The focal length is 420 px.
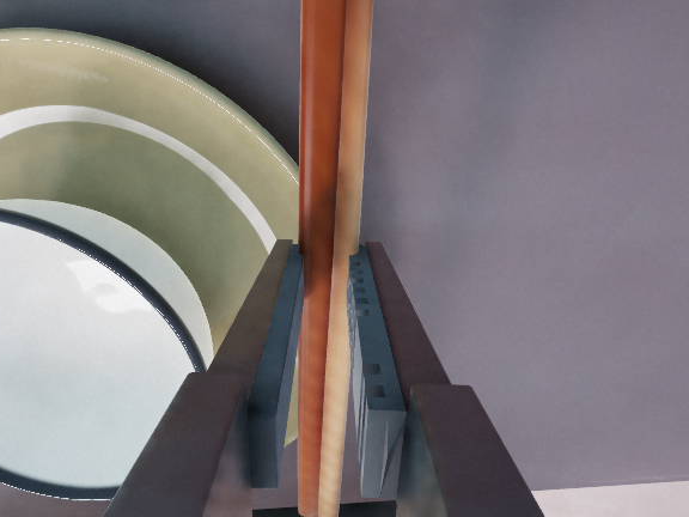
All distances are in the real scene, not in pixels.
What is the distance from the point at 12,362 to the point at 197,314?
0.322ft

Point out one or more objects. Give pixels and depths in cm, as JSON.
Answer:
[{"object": "light brown chopstick", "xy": [353, 134], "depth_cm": 7.1}]

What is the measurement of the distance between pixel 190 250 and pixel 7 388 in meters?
0.092

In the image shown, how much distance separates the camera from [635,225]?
0.551ft

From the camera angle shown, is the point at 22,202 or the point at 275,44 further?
the point at 275,44

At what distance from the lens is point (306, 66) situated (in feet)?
0.210

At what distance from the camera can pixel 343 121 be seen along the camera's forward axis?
70 millimetres

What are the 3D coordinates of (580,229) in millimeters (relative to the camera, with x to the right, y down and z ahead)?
(90, -11, 169)

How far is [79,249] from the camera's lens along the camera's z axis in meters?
0.099

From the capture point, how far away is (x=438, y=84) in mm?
145

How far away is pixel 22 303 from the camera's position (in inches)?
6.22

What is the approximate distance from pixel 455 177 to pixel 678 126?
0.073 meters

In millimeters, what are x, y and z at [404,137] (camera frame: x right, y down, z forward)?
(21, -44, 152)

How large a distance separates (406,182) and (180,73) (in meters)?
0.086

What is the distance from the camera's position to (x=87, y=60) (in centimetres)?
12.0

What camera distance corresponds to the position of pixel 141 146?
0.145 metres

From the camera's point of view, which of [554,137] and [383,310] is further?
[554,137]

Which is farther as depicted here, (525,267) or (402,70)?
(525,267)
